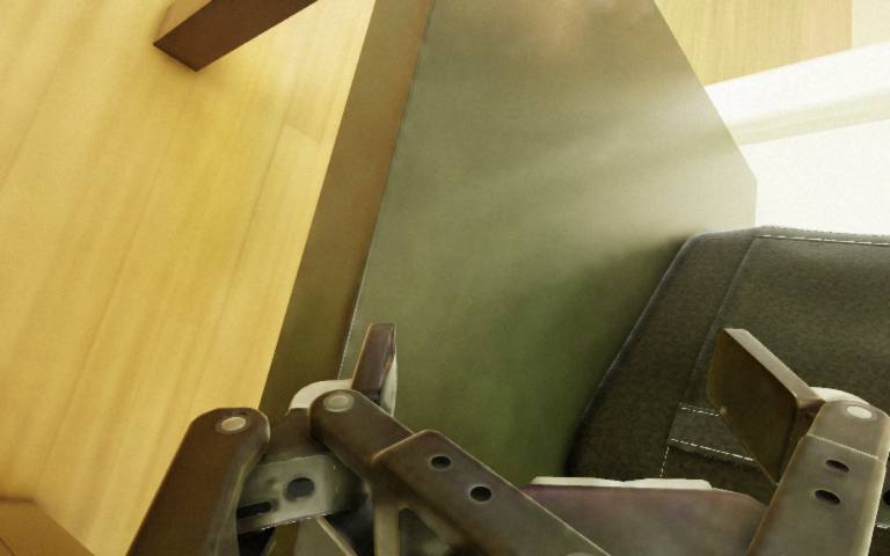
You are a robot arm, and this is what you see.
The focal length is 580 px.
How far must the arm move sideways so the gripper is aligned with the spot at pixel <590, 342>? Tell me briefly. Something like 64 mm right.
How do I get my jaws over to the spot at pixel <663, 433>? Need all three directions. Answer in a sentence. Move 95 mm right, 122 mm down and 125 mm forward.
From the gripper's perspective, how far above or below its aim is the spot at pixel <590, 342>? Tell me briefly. 93 mm down in the wrist view.
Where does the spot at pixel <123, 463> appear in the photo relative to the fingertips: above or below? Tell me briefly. The spot at pixel <123, 463> appears below the fingertips in the photo.
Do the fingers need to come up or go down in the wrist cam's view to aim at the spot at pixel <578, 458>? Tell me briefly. Down, in the image.
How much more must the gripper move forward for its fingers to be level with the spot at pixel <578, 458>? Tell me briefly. Roughly 128 mm ahead of the tips.
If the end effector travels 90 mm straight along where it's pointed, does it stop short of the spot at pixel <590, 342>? Yes
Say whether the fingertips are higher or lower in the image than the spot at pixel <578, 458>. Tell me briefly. The fingertips are higher in the image.
